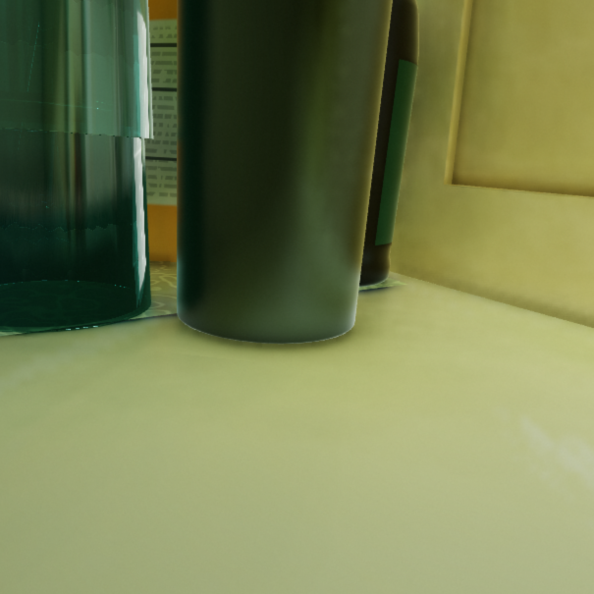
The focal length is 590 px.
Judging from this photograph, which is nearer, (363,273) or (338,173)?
(338,173)

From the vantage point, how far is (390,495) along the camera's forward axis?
0.394 ft

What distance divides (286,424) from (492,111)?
0.742 feet

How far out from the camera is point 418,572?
99 millimetres

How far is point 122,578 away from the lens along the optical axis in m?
0.092

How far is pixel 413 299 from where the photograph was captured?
287 mm

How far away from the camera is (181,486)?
4.63 inches

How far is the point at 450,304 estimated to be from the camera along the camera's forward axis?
0.283 meters

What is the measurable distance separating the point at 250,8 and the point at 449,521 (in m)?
0.151

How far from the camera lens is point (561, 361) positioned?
211 mm

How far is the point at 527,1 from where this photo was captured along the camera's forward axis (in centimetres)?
28.2

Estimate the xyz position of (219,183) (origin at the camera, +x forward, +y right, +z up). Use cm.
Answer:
(19.3, -2.6, 3.8)

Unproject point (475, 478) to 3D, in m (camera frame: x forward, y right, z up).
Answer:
(0.129, 0.039, -0.039)

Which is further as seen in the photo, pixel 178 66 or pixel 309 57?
pixel 178 66

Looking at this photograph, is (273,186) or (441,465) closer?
(441,465)

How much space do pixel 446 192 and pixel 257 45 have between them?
172 millimetres

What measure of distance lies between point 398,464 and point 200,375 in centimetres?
6.8
